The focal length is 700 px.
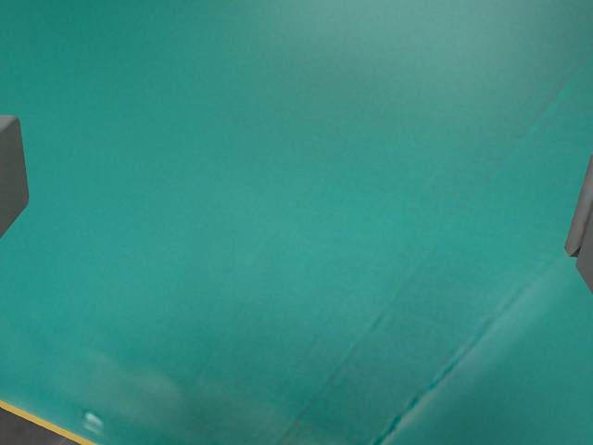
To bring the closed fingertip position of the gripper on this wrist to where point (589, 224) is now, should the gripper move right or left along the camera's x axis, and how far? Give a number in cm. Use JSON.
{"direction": "right", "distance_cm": 3.1}

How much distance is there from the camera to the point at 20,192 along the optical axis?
0.257 feet

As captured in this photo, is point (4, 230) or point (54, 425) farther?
point (54, 425)

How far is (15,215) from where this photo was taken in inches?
3.04

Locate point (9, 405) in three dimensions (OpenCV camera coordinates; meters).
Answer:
(-0.118, 0.075, 0.286)

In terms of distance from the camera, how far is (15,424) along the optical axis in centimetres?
50.4

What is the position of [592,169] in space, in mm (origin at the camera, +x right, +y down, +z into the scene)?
(32, -6, 76)

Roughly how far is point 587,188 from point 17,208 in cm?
6.3

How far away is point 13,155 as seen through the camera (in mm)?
75

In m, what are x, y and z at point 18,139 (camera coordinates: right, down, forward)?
(-0.031, -0.009, 0.077)

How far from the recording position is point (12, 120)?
7.5cm

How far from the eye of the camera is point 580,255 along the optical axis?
0.08m

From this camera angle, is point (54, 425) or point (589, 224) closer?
point (589, 224)

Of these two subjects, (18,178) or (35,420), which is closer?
(18,178)

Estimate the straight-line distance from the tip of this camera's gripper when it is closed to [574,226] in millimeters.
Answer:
31

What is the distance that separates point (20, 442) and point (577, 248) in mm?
515

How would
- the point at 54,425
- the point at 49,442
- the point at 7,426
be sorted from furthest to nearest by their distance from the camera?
the point at 49,442 > the point at 7,426 > the point at 54,425

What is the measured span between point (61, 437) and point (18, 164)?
22.61 inches

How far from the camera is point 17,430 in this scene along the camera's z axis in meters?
0.51

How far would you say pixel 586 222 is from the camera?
77 mm

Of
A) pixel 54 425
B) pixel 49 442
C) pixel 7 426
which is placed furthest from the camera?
pixel 49 442

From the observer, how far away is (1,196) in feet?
0.24

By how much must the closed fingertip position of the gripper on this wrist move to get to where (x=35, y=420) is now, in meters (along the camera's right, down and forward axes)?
(-0.108, 0.086, 0.207)
